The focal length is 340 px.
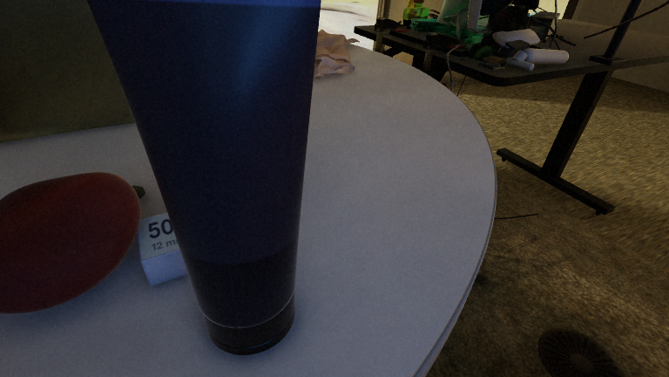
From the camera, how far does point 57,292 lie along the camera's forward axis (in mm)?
201

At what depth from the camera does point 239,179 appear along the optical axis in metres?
0.145

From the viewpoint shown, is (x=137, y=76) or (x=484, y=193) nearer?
(x=137, y=76)

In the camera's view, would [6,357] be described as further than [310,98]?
Yes

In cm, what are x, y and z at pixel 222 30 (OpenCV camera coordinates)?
(-4.1, -5.8, 12.3)

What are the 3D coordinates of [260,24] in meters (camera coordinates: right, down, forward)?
(-0.027, -0.060, 0.124)

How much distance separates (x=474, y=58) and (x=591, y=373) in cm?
92.5

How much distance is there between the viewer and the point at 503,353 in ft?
3.215

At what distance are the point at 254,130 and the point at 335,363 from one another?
151 millimetres

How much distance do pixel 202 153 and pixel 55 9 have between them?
38.7 cm

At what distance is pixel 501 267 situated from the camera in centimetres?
125.8

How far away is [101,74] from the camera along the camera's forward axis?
421mm

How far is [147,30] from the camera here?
122 mm

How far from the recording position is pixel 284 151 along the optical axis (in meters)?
0.147

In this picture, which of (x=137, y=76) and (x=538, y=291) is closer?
(x=137, y=76)

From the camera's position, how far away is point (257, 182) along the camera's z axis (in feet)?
0.484

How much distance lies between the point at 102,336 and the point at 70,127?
34.2cm
